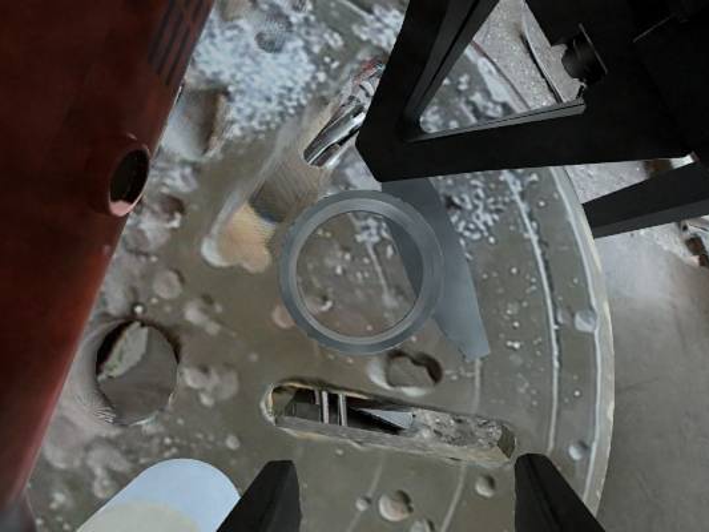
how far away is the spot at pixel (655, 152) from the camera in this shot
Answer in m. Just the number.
0.09
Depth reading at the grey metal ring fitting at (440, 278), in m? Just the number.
0.13
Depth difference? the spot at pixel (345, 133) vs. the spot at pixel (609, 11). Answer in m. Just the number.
0.53
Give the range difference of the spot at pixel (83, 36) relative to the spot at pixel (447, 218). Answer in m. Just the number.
-0.04
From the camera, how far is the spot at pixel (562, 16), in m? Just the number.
0.09
